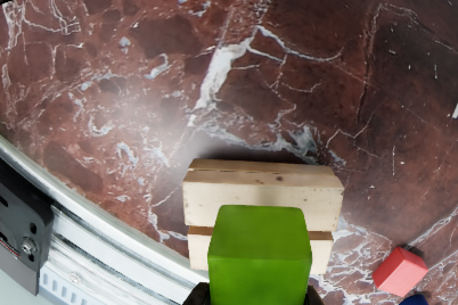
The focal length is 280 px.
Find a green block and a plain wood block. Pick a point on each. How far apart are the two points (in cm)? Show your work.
Green block: pixel (270, 238), depth ≈ 8.0 cm
Plain wood block: pixel (228, 164), depth ≈ 14.3 cm
Offset across the image ≈ 3.0 cm
Depth offset = 14.3 − 8.0 = 6.3 cm
Total distance = √(offset across the image² + depth offset²) = √(3.0² + 6.3²) = 7.0 cm
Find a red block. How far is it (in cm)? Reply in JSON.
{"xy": [387, 278], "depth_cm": 16.3}
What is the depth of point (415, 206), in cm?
15.8
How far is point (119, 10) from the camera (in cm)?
11.7
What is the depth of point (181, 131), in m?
0.143
